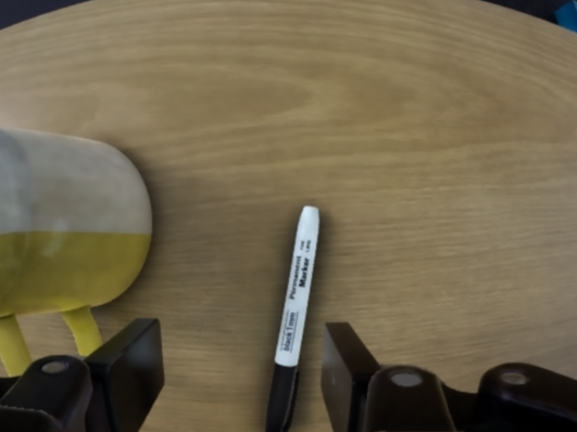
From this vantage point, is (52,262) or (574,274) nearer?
(52,262)

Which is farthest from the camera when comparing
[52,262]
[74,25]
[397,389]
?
[74,25]

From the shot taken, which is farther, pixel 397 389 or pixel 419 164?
pixel 419 164

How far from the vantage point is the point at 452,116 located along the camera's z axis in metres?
0.195

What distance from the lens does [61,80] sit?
183 mm

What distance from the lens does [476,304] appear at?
0.629 ft

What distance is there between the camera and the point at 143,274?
0.182m

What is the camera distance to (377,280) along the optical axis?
189 millimetres

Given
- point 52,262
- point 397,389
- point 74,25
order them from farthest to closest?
point 74,25 > point 52,262 > point 397,389

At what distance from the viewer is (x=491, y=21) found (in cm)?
20.0

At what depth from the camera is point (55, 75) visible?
183 mm

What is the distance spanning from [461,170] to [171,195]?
6.75 inches

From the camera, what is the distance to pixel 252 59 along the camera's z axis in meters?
0.189

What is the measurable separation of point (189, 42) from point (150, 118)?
5.3 cm

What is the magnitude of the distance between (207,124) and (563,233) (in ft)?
0.829

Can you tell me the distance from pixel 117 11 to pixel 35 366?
229 millimetres

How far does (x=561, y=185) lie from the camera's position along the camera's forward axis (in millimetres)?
198

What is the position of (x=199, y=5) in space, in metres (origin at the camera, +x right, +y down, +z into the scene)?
(-0.055, -0.135, 0.189)

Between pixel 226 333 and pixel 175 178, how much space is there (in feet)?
0.300

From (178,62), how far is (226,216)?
98 mm

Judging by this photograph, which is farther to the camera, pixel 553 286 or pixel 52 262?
pixel 553 286

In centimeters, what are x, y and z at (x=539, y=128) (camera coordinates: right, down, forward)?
(17.9, -6.4, 19.8)

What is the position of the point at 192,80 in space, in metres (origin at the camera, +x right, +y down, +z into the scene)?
(-0.055, -0.080, 0.187)
